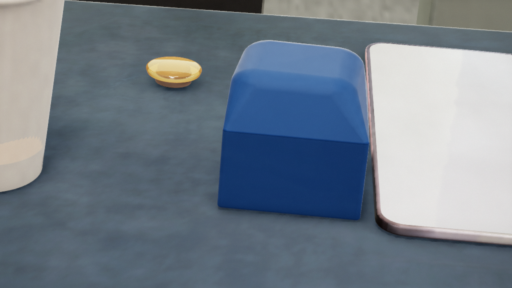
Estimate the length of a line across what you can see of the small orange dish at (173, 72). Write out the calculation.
True size ~ 2.8 cm
Edges: (147, 72), (201, 72)
Size in the image = 201 - 147 = 54 px
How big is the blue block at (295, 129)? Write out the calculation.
True size ~ 8.0 cm
Edges: (288, 213), (304, 44)
Size in the image = sqrt((304 - 288)**2 + (213 - 44)**2) = 170 px
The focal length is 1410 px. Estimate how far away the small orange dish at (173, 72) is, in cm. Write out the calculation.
Distance from the camera = focal length * true size / size in the image = 1410 * 2.8 / 54 = 73.1 cm
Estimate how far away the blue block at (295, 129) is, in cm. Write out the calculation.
Distance from the camera = focal length * true size / size in the image = 1410 * 8.0 / 170 = 66.4 cm
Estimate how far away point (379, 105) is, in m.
0.726
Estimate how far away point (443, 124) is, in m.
0.710
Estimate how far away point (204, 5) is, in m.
0.982
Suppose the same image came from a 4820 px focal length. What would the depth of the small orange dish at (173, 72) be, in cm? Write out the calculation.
Distance from the camera = focal length * true size / size in the image = 4820 * 2.8 / 54 = 249.9 cm
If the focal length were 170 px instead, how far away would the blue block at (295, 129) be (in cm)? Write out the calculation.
Distance from the camera = focal length * true size / size in the image = 170 * 8.0 / 170 = 8.0 cm
